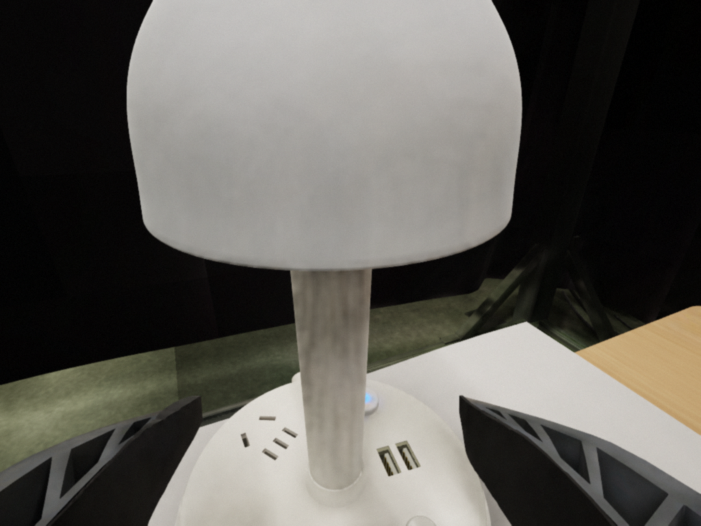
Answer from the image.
How far away from the viewer does point (456,394) sit? I need it in cm.
Roughly 22.8 cm
Depth estimate for point (565,408), please. I need it in cm.
Roughly 21.9 cm
If I'm looking through this camera, how far away is point (393,516)? I need it in cm.
Roughly 13.5 cm
